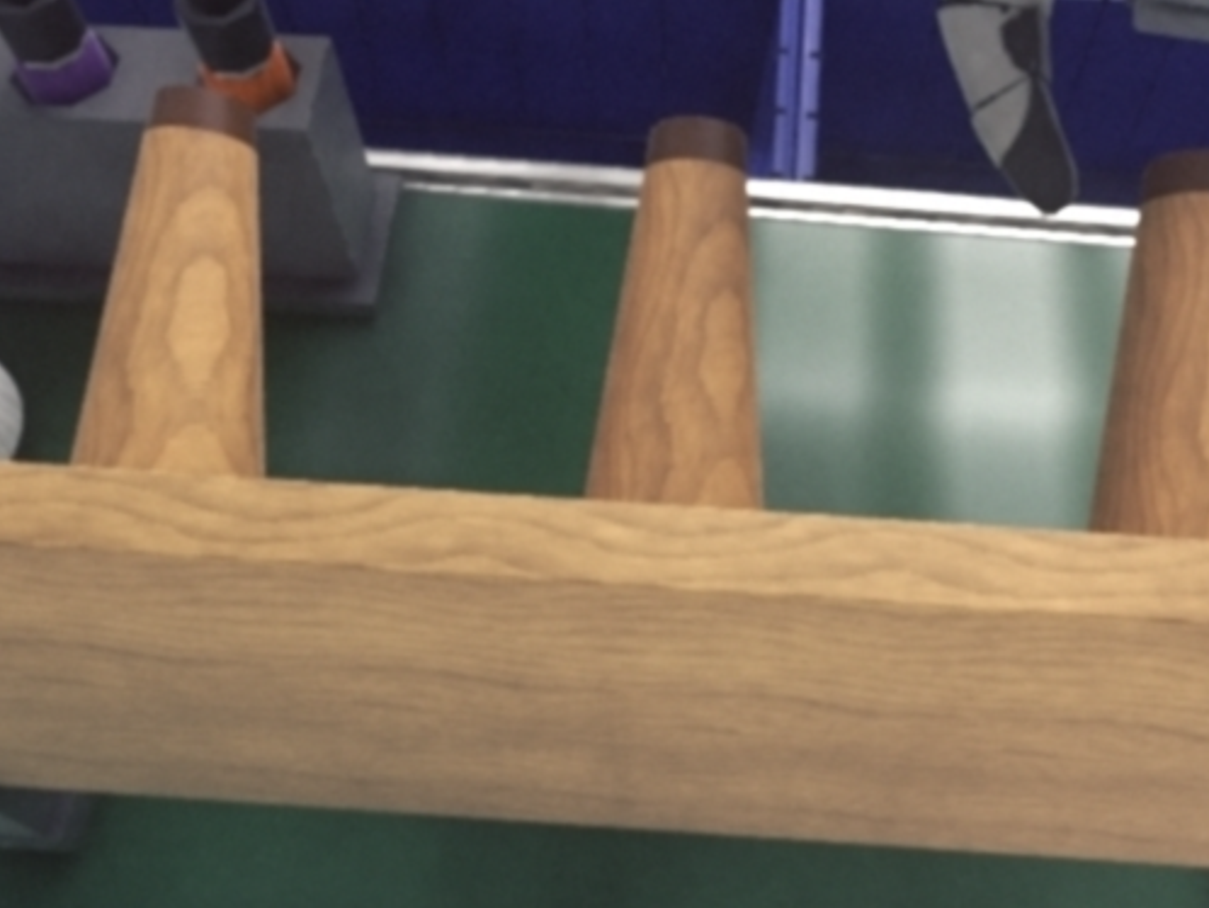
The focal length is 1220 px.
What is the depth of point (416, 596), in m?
0.192
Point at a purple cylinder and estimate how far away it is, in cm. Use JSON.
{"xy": [35, 8], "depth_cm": 36.7}
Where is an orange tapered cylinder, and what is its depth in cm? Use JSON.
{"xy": [229, 1], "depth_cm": 37.8}
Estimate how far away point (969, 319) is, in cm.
46.5
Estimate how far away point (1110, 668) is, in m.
0.201
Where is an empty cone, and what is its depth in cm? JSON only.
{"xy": [1195, 280], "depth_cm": 29.0}
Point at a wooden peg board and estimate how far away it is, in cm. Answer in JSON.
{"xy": [877, 717], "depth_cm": 23.0}
